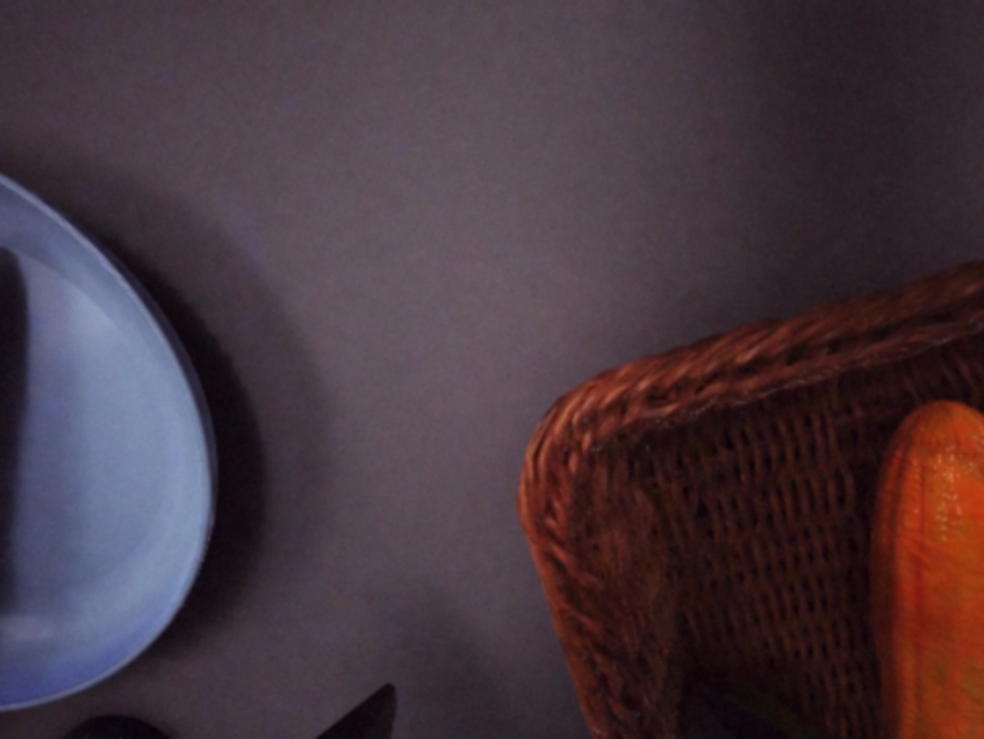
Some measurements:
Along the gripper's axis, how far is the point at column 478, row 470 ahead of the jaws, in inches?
3.2 inches.

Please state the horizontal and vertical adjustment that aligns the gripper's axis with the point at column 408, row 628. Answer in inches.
Left 1.9 inches, down 1.8 inches.

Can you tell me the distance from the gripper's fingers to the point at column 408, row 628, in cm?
11.1 centimetres.

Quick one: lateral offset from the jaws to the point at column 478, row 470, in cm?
Left 1.9 centimetres.

